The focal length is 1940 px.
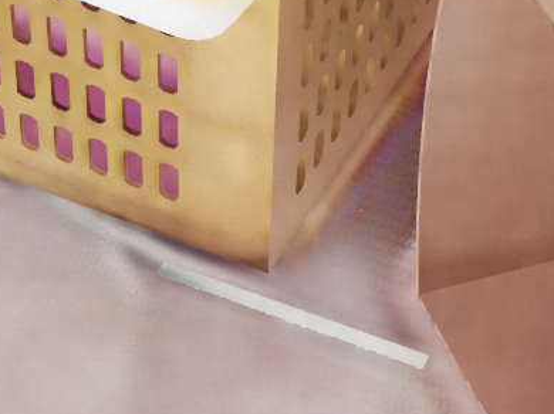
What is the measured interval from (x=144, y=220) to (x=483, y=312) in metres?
0.192

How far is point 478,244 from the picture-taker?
1.034m

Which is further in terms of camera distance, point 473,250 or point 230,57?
point 473,250

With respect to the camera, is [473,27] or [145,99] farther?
[145,99]

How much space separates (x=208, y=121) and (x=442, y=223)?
0.135 metres

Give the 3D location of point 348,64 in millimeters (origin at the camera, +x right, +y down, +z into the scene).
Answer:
(39, -78, 1061)

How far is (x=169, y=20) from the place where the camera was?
2.254 feet

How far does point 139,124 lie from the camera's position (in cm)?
112.4

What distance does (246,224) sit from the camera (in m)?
1.033

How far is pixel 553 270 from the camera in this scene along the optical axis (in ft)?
3.464

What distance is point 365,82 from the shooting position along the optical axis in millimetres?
1119

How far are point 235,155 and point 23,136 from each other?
138 mm

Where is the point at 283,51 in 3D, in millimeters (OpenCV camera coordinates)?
(3, -76, 950)

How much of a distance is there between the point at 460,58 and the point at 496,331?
159mm

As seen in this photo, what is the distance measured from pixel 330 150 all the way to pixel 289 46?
0.139 meters

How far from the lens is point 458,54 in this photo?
3.097 feet

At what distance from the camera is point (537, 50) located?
3.146ft

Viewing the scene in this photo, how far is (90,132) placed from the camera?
1.041 meters

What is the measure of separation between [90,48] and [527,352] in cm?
33.7

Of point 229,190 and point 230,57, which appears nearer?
point 230,57

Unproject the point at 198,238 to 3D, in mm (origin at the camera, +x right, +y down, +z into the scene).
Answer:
(-43, 17, 1058)
